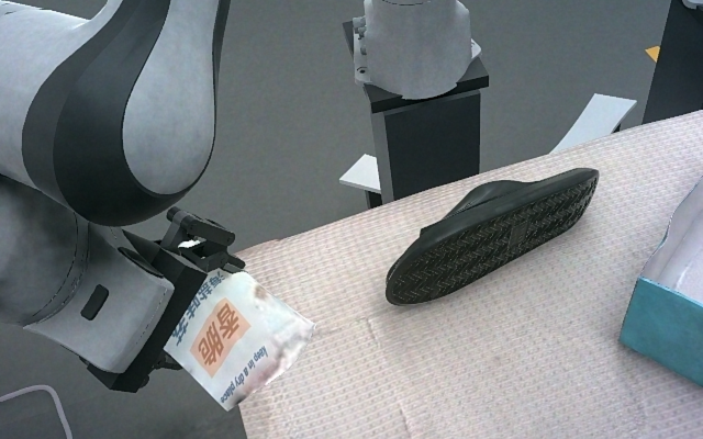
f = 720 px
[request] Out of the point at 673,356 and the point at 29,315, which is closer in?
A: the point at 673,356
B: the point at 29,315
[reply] B: the point at 29,315
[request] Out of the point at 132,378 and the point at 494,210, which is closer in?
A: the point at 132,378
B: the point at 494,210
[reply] A: the point at 132,378
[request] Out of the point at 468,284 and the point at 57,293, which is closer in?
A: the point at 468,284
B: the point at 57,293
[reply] B: the point at 57,293
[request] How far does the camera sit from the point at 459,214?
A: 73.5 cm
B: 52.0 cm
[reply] A: 73.5 cm
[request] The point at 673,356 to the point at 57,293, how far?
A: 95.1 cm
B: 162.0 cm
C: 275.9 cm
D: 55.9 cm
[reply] D: 55.9 cm
